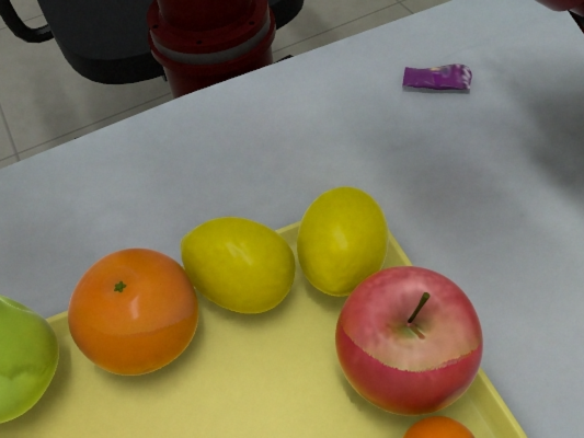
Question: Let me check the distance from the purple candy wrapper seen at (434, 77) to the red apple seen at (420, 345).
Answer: 29.0 centimetres

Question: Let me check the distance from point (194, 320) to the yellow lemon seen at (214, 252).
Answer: 4.3 centimetres

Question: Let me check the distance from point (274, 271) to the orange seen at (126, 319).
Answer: 9.0 centimetres

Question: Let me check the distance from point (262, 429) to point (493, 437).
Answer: 13.3 centimetres

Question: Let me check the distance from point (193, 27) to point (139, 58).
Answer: 42.9 centimetres

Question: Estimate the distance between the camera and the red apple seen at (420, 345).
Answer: 30.8 centimetres

